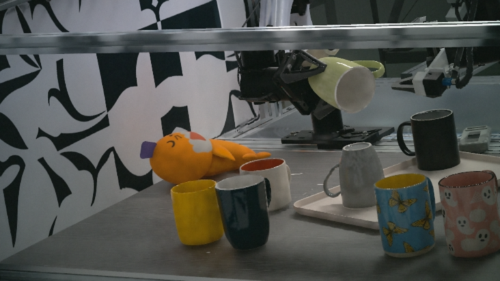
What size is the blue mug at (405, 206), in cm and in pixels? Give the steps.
Actual size ≈ 14.0 cm
Opposite edges: (401, 174), (412, 256)
Apparent size = √((412 - 401)² + (256 - 174)²) = 83 px
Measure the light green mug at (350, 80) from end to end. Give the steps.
Actual size ≈ 9.3 cm
Opposite edges: (325, 68), (374, 93)
Apparent size = √((374 - 325)² + (93 - 68)²) = 55 px
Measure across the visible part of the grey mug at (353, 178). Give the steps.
Actual size ≈ 12.1 cm
Opposite edges: (345, 208), (365, 142)
Apparent size = √((365 - 345)² + (208 - 142)²) = 69 px
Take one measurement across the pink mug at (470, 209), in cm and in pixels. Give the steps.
Actual size ≈ 14.3 cm
Opposite edges: (466, 171), (477, 257)
Apparent size = √((477 - 466)² + (257 - 171)²) = 87 px
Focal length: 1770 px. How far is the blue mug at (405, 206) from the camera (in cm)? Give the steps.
Distance from the camera = focal length · actual size / apparent size = 1770 · 14.0 / 83 = 298.6 cm
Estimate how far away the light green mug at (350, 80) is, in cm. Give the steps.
Distance from the camera = focal length · actual size / apparent size = 1770 · 9.3 / 55 = 299.3 cm
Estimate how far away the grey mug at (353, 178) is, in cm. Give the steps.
Distance from the camera = focal length · actual size / apparent size = 1770 · 12.1 / 69 = 310.4 cm
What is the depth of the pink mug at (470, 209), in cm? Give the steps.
Distance from the camera = focal length · actual size / apparent size = 1770 · 14.3 / 87 = 290.9 cm
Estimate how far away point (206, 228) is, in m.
3.039
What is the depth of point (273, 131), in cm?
380.3
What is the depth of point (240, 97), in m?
3.131
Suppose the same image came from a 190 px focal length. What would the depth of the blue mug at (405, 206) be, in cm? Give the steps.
Distance from the camera = focal length · actual size / apparent size = 190 · 14.0 / 83 = 32.0 cm
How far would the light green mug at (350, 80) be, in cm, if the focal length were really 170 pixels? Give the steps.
Distance from the camera = focal length · actual size / apparent size = 170 · 9.3 / 55 = 28.7 cm
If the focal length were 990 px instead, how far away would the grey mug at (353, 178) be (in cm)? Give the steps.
Distance from the camera = focal length · actual size / apparent size = 990 · 12.1 / 69 = 173.6 cm
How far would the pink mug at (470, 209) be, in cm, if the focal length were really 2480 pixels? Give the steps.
Distance from the camera = focal length · actual size / apparent size = 2480 · 14.3 / 87 = 407.6 cm
